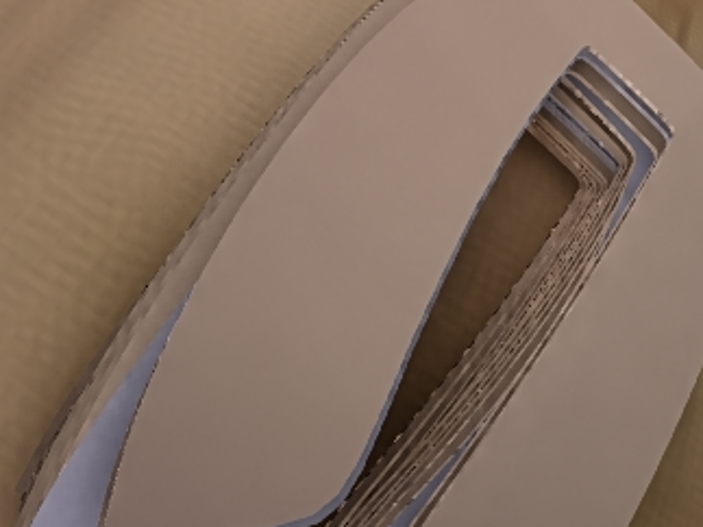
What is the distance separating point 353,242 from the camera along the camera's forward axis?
7.2 centimetres

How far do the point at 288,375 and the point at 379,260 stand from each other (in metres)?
0.017

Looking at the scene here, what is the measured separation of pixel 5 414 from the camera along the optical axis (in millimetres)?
75

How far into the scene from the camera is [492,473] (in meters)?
0.069

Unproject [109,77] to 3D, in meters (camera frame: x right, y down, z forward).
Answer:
(-0.036, -0.027, 0.094)

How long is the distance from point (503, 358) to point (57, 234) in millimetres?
62

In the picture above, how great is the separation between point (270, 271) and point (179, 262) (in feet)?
0.043

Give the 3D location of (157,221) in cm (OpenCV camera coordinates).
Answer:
(-2.7, -0.6, 9.0)

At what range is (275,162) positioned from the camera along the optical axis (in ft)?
0.235

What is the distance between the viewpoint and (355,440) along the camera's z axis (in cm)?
6.5

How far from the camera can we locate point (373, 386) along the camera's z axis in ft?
0.222

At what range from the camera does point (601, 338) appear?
8.1 centimetres

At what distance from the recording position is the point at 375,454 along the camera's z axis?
9.1 centimetres

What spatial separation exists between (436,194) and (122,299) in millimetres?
42

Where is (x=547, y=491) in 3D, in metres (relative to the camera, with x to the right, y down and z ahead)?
(0.022, 0.026, 0.071)

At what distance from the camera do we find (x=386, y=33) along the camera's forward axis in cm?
8.4

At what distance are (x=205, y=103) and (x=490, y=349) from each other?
2.23 inches
